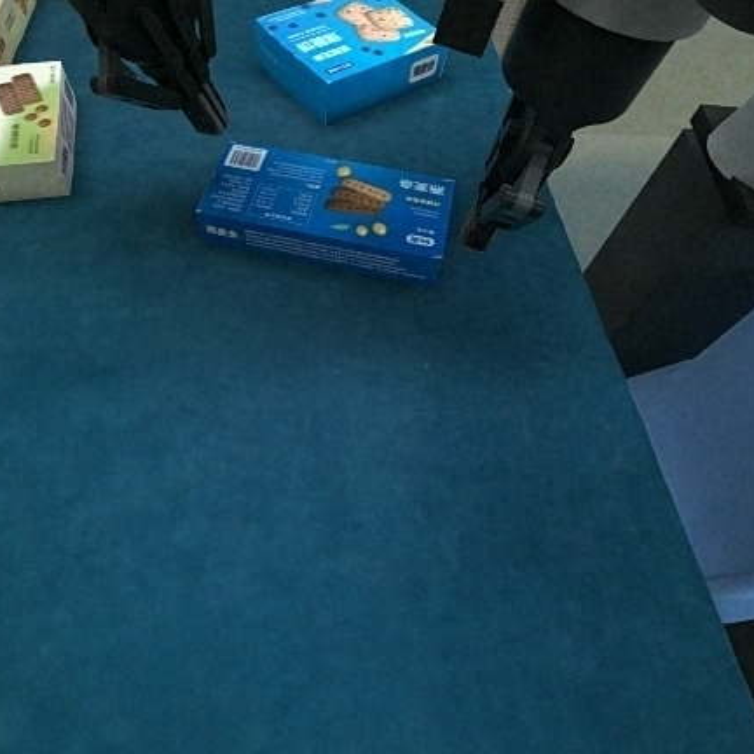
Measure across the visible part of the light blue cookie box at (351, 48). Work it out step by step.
True size ≈ 18.0 cm
Endpoints: (274, 80), (423, 20)
Size in the image = √((423 - 274)² + (80 - 20)²) = 161 px
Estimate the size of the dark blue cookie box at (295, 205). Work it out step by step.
True size ≈ 21.1 cm
Endpoints: (206, 188), (446, 234)
Size in the image = √((446 - 206)² + (234 - 188)²) = 244 px
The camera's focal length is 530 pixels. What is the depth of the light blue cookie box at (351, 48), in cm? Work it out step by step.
Depth = focal length · true size / size in the image = 530 · 18.0 / 161 = 59.3 cm
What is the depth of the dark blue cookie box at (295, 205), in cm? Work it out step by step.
Depth = focal length · true size / size in the image = 530 · 21.1 / 244 = 45.8 cm
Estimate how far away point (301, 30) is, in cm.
58.0
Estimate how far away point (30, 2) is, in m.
0.666
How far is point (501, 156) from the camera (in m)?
0.326
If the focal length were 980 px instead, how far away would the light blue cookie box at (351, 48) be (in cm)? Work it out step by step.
Depth = focal length · true size / size in the image = 980 · 18.0 / 161 = 109.6 cm
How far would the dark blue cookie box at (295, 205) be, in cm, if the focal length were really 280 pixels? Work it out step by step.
Depth = focal length · true size / size in the image = 280 · 21.1 / 244 = 24.2 cm
